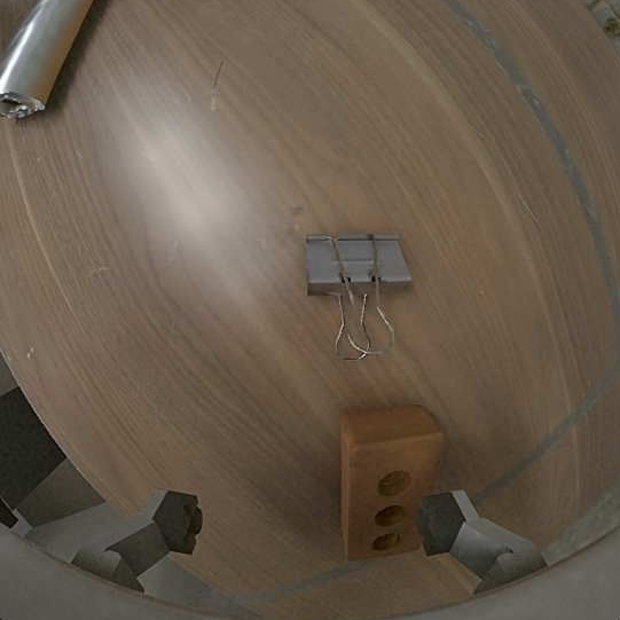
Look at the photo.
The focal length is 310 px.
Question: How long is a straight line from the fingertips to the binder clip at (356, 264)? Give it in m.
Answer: Approximately 0.114 m.

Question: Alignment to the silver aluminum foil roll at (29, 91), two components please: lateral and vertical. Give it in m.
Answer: Needs 0.192 m left and 0.208 m up to point at the silver aluminum foil roll at (29, 91).

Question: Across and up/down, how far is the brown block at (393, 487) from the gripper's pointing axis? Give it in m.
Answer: The in-plane displacement from the gripper axis to the brown block at (393, 487) amounts to 0.050 m right and 0.051 m down.

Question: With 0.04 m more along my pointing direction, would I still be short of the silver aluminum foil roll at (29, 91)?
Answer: yes

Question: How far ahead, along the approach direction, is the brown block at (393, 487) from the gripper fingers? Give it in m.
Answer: About 0.060 m, forward only.

